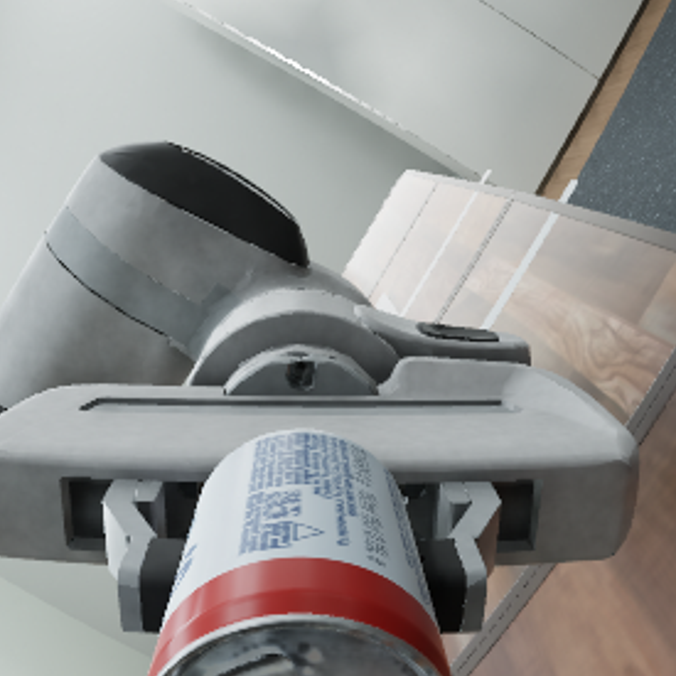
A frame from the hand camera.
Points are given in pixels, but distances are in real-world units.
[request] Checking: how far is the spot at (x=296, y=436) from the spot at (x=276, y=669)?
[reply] approximately 7.7 centimetres
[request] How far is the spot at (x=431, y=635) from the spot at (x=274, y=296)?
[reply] approximately 20.1 centimetres
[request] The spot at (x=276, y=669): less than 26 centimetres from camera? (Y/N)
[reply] Y
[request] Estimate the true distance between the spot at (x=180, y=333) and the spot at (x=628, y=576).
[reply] approximately 22.4 centimetres
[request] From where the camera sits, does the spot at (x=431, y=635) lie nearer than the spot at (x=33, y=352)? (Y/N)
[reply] Y
